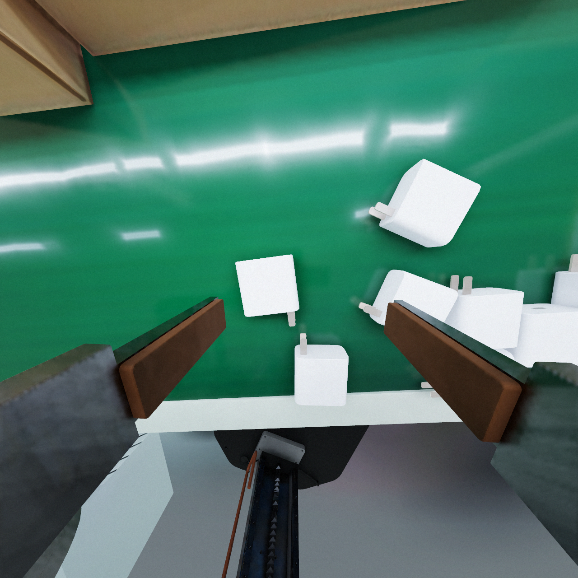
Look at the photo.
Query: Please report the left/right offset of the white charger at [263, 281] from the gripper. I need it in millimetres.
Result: Left by 33 millimetres.
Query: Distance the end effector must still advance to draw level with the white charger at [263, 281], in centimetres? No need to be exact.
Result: 7 centimetres.
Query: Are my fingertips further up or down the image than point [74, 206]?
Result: Down.
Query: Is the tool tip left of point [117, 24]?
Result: Nope.
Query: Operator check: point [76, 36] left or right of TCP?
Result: Left.
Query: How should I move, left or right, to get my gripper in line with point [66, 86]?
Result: Left.
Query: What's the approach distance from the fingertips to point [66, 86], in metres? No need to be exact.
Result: 0.09 metres.
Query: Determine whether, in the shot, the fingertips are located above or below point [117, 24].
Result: Below.
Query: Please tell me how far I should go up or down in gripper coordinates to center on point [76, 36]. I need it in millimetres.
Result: Up by 188 millimetres.
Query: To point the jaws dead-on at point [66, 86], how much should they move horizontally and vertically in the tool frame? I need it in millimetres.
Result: Left by 192 millimetres, up by 153 millimetres.
